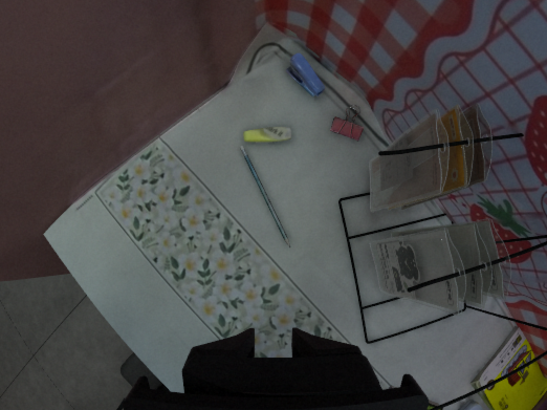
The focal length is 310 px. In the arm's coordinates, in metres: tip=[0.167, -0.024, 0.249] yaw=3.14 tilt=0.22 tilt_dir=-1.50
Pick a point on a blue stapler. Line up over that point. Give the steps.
Blue stapler: pixel (299, 66)
Going straight down, the gripper lands at: (274, 279)
Gap right in the picture ≈ 0.044 m
Gap up in the picture ≈ 0.354 m
Picture right, in the arm's axes = (cos(yaw), sin(yaw)) = (cos(3.14), sin(3.14)) = (-1.000, 0.002)
Picture up, in the arm's axes = (-sin(yaw), cos(yaw)) = (-0.002, -1.000)
Move = gap right × picture right + gap up × picture up = 0.044 × (-1.000, 0.002) + 0.354 × (-0.002, -1.000) = (-0.045, -0.354) m
New position = tip + move = (0.167, -0.024) + (-0.045, -0.354) = (0.122, -0.378) m
Length of the move = √((-0.045)² + (-0.354)²) = 0.357 m
Lined up before the move (within 0.02 m)? 0.357 ≥ 0.02, so no
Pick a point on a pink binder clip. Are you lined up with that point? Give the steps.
Pink binder clip: pixel (349, 131)
Going straight down, the gripper lands at: (274, 279)
Gap right in the picture ≈ 0.134 m
Gap up in the picture ≈ 0.253 m
Picture right, in the arm's axes = (cos(yaw), sin(yaw)) = (cos(3.14), sin(3.14)) = (-1.000, 0.002)
Picture up, in the arm's axes = (-sin(yaw), cos(yaw)) = (-0.002, -1.000)
Move = gap right × picture right + gap up × picture up = 0.134 × (-1.000, 0.002) + 0.253 × (-0.002, -1.000) = (-0.135, -0.253) m
New position = tip + move = (0.167, -0.024) + (-0.135, -0.253) = (0.032, -0.277) m
Length of the move = √((-0.135)² + (-0.253)²) = 0.287 m
Lined up (within 0.02 m)? 0.287 ≥ 0.02, so no
